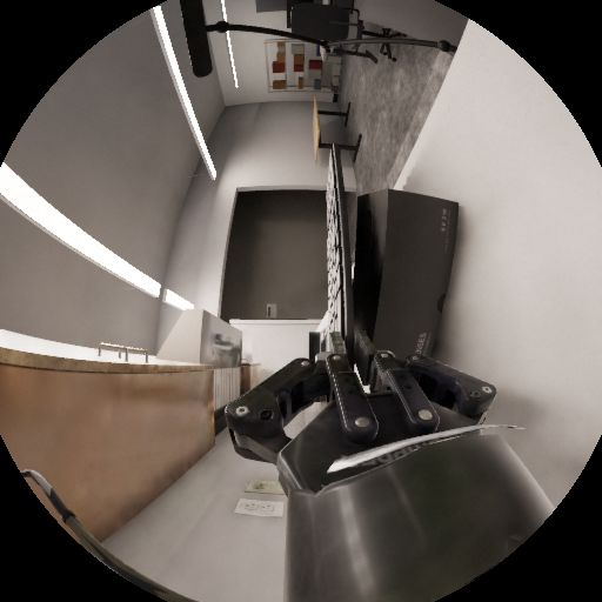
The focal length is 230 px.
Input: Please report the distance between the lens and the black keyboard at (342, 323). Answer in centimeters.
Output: ~17.5 cm
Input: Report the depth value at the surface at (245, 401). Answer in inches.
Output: ~3.4 in
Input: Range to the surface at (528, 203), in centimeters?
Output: ~8.3 cm
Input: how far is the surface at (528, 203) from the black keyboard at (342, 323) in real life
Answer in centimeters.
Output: ~16.7 cm
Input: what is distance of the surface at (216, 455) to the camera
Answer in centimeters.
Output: ~66.7 cm
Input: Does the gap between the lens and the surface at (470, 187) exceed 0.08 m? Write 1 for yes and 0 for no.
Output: 1
